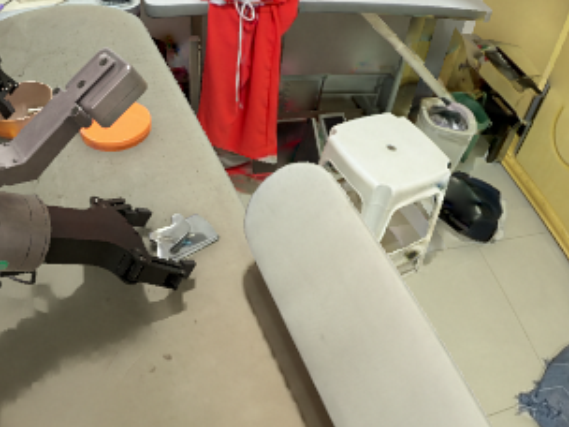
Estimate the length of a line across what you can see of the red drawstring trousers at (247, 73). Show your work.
Actual size ≈ 21.5 cm
Edge pixels: (204, 67), (280, 79)
Size in pixels = √((280 − 204)² + (79 − 67)²) = 77 px
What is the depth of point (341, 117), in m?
1.920
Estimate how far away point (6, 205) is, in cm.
31.9
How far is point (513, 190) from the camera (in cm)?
189.0
